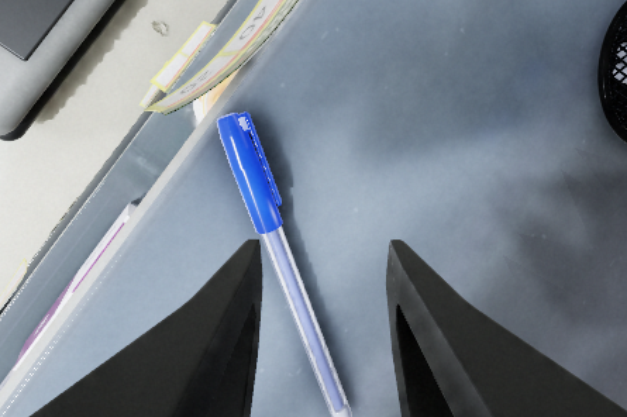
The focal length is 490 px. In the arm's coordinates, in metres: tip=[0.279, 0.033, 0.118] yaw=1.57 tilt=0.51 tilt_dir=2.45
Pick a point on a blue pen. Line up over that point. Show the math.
Blue pen: pixel (337, 406)
Where the gripper would land: (262, 200)
Error right in the image ~ 0.030 m
Error up in the image ~ -0.090 m
Image right, in the arm's axes = (cos(yaw), sin(yaw)) = (cos(1.57), sin(1.57)) = (0.001, 1.000)
Image up, in the arm's axes = (-sin(yaw), cos(yaw)) = (-1.000, 0.001)
Move = error right * image right + error up * image up = 0.030 * (0.001, 1.000) + (-0.090) * (-1.000, 0.001) = (0.090, 0.030) m
Target = tip + move = (0.279, 0.033) + (0.090, 0.030) = (0.369, 0.063) m
Distance to move = sqrt(0.090**2 + 0.030**2) = 0.095 m
Lined up before moving (within 0.02 m)? 0.095 >= 0.02, so no
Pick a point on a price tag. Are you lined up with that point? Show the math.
Price tag: pixel (275, 14)
Where the gripper would land: (262, 200)
Error right in the image ~ 0.016 m
Error up in the image ~ 0.071 m
Image right, in the arm's axes = (cos(yaw), sin(yaw)) = (cos(1.57), sin(1.57)) = (0.001, 1.000)
Image up, in the arm's axes = (-sin(yaw), cos(yaw)) = (-1.000, 0.001)
Move = error right * image right + error up * image up = 0.016 * (0.001, 1.000) + 0.071 * (-1.000, 0.001) = (-0.071, 0.016) m
Target = tip + move = (0.279, 0.033) + (-0.071, 0.016) = (0.208, 0.049) m
Distance to move = sqrt((-0.071)**2 + 0.016**2) = 0.073 m
Lined up (within 0.02 m)? 0.073 >= 0.02, so no
